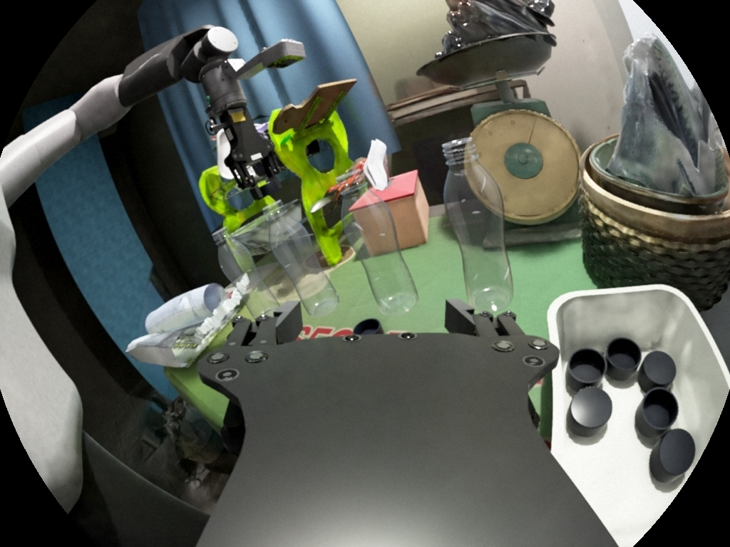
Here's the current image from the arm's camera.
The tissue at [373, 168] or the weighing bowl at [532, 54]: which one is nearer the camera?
The weighing bowl
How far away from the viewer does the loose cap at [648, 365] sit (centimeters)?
12.2 centimeters
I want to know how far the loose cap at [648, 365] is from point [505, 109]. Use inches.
19.3 inches
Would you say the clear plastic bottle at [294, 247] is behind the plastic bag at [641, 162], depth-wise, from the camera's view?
Yes
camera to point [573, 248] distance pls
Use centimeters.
33.5 centimeters
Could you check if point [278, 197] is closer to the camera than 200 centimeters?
Yes
